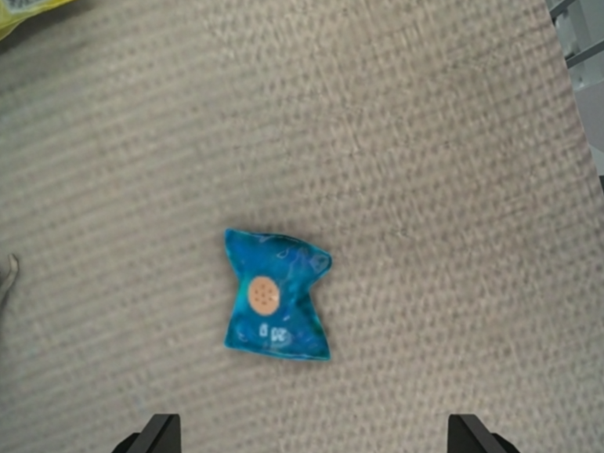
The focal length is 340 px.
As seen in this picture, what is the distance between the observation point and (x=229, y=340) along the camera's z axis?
0.220 m

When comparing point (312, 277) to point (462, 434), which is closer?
point (462, 434)

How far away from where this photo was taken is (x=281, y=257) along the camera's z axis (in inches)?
8.41

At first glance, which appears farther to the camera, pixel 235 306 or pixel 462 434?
pixel 235 306

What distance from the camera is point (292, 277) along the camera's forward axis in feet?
0.696

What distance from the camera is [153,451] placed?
0.087 metres

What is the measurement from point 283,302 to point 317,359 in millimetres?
47

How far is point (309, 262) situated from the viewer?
21.7 cm

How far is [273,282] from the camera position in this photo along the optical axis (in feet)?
0.685

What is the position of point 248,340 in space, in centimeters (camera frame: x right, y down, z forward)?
(-3.5, 7.4, 21.7)

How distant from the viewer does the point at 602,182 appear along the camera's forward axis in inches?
19.38

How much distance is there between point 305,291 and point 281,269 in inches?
0.87

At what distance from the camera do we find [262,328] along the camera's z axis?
0.214 meters

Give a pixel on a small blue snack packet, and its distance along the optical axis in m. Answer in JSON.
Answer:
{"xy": [267, 317], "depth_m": 0.211}

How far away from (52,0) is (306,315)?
0.239m

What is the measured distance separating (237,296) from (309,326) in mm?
50

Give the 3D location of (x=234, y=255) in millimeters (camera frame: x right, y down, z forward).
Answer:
(-44, 19, 218)
